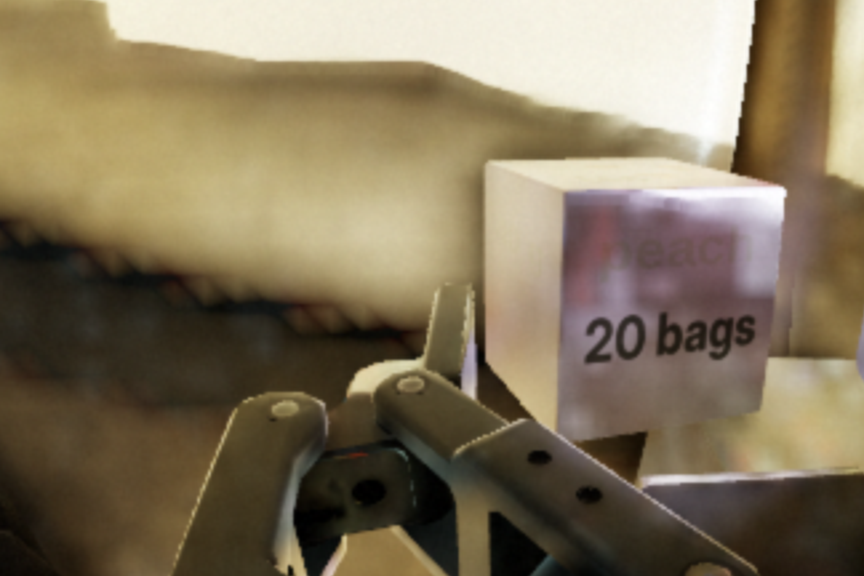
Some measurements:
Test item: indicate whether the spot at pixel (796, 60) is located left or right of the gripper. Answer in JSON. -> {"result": "right"}
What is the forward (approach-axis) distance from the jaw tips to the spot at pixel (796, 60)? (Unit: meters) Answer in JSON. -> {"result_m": 0.090}
